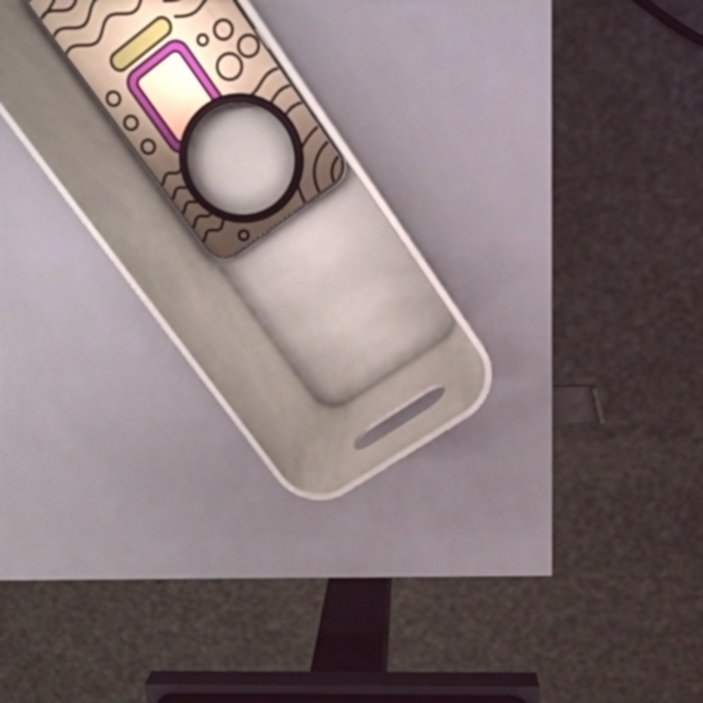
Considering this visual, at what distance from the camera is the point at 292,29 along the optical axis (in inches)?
14.25

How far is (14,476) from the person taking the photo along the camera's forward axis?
42.4 centimetres

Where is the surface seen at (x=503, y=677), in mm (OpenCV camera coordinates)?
(80, 172, 426)

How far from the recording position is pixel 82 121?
1.115ft

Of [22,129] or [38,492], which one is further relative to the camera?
[38,492]

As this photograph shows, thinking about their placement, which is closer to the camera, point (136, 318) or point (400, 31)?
point (400, 31)

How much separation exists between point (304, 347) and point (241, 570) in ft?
0.420

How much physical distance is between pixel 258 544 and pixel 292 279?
0.143 meters

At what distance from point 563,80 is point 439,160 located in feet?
2.142

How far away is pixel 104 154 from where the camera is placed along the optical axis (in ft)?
1.116

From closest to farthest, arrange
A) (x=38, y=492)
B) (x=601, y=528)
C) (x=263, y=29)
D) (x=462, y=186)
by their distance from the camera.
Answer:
(x=263, y=29) < (x=462, y=186) < (x=38, y=492) < (x=601, y=528)

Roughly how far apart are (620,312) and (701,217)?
0.145 meters

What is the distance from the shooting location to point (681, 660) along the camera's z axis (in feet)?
3.685

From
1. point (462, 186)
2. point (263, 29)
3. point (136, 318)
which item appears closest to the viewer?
point (263, 29)

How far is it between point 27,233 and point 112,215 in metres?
0.103

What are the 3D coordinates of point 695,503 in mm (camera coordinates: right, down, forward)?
(454, 200, 1064)

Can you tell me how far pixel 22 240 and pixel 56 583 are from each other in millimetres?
898

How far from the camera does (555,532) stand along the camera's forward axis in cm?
108.8

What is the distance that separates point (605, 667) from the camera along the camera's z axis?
1134 mm

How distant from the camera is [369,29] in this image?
0.360m

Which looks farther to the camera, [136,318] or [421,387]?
[136,318]

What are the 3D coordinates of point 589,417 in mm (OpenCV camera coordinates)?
(130, 36, 441)

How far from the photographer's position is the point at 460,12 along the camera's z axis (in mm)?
355
